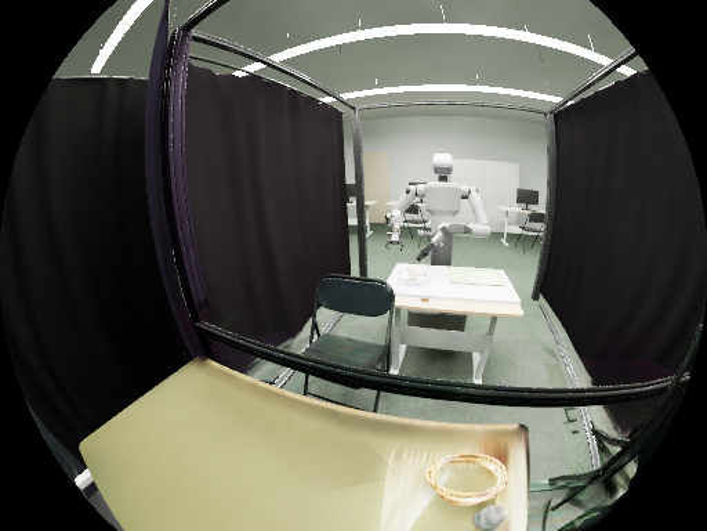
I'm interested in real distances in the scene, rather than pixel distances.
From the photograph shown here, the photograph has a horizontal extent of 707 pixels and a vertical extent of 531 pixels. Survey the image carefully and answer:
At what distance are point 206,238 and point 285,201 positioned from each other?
0.714 meters

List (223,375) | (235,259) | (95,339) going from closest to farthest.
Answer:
(223,375), (95,339), (235,259)

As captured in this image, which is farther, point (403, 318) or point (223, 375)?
point (403, 318)

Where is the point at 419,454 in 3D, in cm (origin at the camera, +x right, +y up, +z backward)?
(13.5, -38.7, -38.6)

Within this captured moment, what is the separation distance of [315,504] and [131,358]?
4.519 ft

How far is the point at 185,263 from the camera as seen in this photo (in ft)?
2.709

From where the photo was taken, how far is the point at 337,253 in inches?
105.02

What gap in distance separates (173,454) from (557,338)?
8.290 feet

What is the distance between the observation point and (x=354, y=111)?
7.421 feet

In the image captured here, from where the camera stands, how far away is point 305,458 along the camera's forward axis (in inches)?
15.53

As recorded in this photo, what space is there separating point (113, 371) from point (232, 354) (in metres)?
0.816

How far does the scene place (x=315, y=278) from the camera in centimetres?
221.2

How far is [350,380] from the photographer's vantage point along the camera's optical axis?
638 mm

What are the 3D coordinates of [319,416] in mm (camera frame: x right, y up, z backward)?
(-81, -364, -507)

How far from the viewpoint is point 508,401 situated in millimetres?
475

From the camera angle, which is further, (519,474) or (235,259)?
(235,259)

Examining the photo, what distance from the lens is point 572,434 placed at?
750mm
